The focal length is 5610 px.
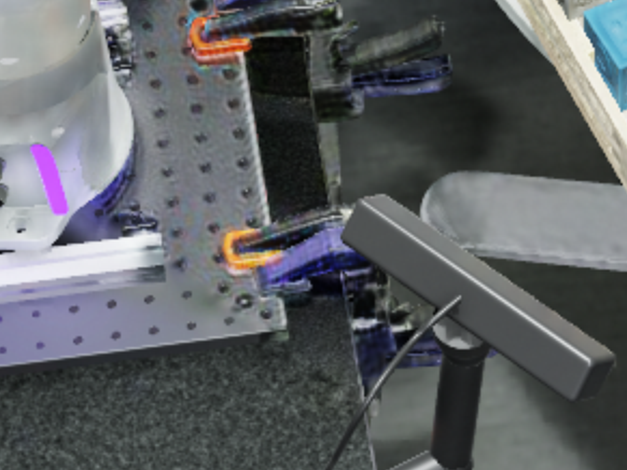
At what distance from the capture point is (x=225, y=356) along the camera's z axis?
3.71 m

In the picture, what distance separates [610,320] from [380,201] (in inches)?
57.06

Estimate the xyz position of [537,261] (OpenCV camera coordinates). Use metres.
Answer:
(0.187, 0.022, 4.676)

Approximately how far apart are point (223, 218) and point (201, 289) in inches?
2.34

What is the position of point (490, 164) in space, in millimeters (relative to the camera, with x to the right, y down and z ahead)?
(149, -59, 4735)

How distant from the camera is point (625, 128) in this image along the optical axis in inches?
148.97

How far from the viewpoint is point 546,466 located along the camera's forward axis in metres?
4.56

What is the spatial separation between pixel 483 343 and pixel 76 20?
0.55 meters

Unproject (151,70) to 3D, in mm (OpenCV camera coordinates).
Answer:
(-111, -113, 3839)

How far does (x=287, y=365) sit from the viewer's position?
12.169 feet

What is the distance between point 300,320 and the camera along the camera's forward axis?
3730mm

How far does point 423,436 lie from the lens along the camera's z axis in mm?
4582

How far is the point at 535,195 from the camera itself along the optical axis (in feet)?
15.41

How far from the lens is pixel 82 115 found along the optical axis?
3.69 m

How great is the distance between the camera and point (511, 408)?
4.59m
